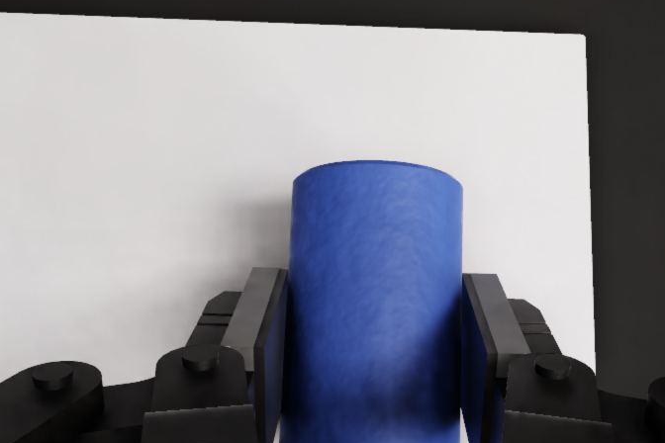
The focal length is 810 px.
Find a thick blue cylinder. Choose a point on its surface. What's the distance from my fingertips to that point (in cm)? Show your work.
Where the fingertips would meet: pixel (373, 330), depth ~ 15.3 cm
Thick blue cylinder: pixel (406, 435), depth ~ 13.3 cm
Forward = object depth - fingertip depth = 13.3 - 15.3 = -2.0 cm
Right of the fingertips ~ 0.5 cm
Down from the fingertips ~ 1.6 cm
Straight-line distance = sqrt(forward**2 + right**2 + down**2) = sqrt((-2.0)**2 + 0.5**2 + 1.6**2) = 2.6 cm
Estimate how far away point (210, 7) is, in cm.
20.0
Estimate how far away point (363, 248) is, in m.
0.14
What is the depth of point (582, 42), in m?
0.19
